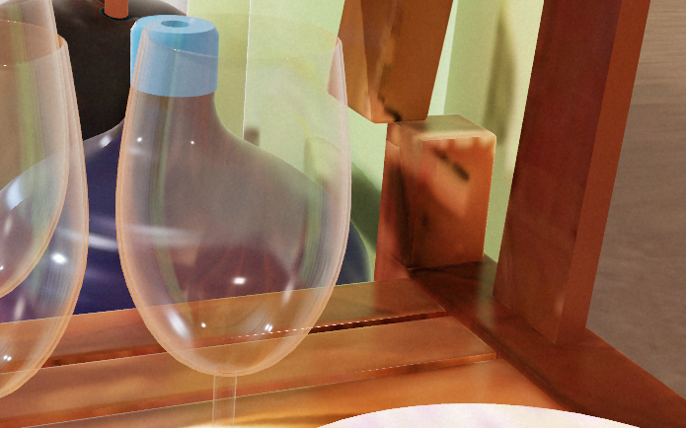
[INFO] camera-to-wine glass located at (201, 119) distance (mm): 422
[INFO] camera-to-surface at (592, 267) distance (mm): 682
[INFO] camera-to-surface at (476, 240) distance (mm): 781
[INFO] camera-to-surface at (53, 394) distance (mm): 611
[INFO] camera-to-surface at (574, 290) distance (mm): 682
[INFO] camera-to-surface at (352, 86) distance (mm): 783
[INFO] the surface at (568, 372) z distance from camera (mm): 661
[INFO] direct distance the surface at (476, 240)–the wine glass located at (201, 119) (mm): 379
